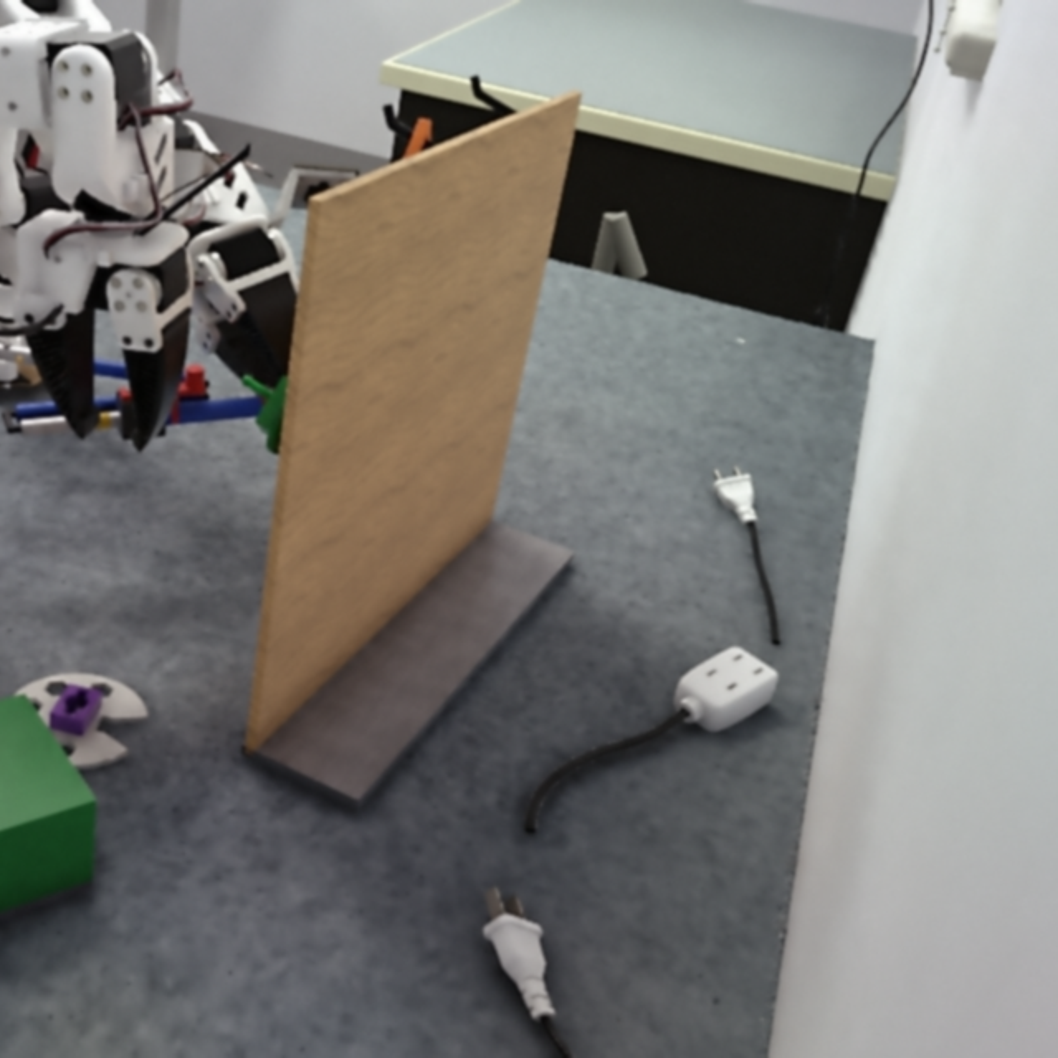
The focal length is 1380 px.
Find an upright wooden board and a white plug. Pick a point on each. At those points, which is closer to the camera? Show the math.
Upright wooden board: pixel (404, 344), depth ≈ 59.5 cm
White plug: pixel (521, 961), depth ≈ 51.7 cm
Compare the depths: 51.7 < 59.5
Closer: white plug
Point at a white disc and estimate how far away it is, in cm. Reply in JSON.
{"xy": [66, 714], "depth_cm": 60.5}
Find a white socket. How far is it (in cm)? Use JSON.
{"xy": [723, 693], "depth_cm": 67.7}
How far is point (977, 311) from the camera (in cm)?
58.5
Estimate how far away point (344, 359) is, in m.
0.546
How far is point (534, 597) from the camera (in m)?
0.747
